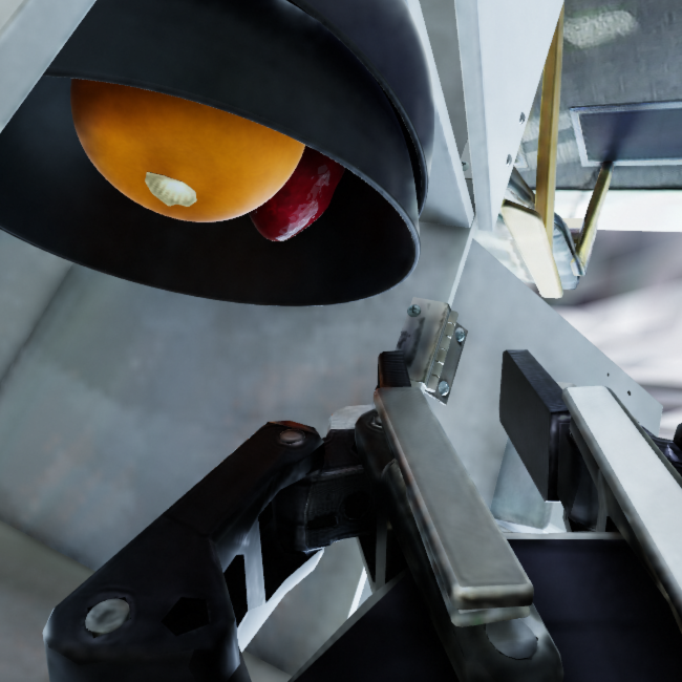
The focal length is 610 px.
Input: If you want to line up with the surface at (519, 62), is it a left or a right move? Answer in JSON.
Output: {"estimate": "right"}
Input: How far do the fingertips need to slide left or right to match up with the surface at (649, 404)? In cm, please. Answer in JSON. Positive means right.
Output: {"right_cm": 20}
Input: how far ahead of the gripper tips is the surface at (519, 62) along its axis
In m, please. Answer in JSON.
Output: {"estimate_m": 0.19}
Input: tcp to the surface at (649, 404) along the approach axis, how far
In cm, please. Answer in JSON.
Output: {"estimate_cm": 26}
